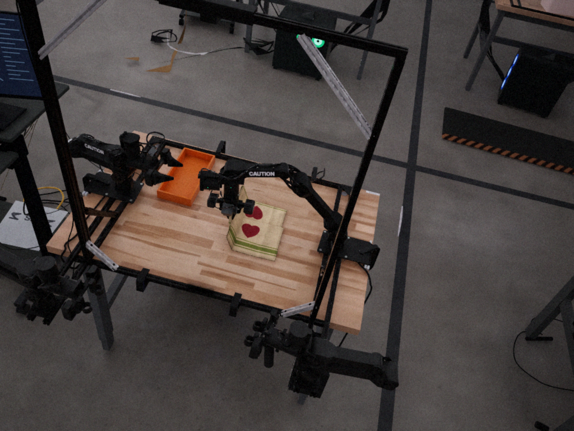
**For this image, determine the depth of the point at [355, 214]. Tell me briefly.**
The point at [355, 214] sits 228 cm from the camera.

**From this vantage point, how far off is the point at [399, 347]? Answer in a sentence.**
The camera sees the point at [399, 347] at a depth of 280 cm.

**Camera distance of the point at [457, 254]? Answer in a sentence.**
The point at [457, 254] has a depth from the camera of 335 cm.

**Need the farther of the point at [1, 99] and the point at [436, 247] from the camera. Answer in a sentence.**
Comparing how far the point at [1, 99] and the point at [436, 247] are from the camera, the farther is the point at [436, 247].

**How much distance lies between the point at [183, 287] and the point at [399, 347], point to point? Answer in a sentence.**
The segment joining the point at [183, 287] and the point at [399, 347] has a length of 144 cm.

**For this image, determine the depth of the point at [223, 216]. Answer in a sentence.**
Looking through the camera, the point at [223, 216] is about 215 cm away.

**How much distance separates the camera from the point at [183, 287]? Tell me briefly.**
The point at [183, 287] sits 188 cm from the camera.

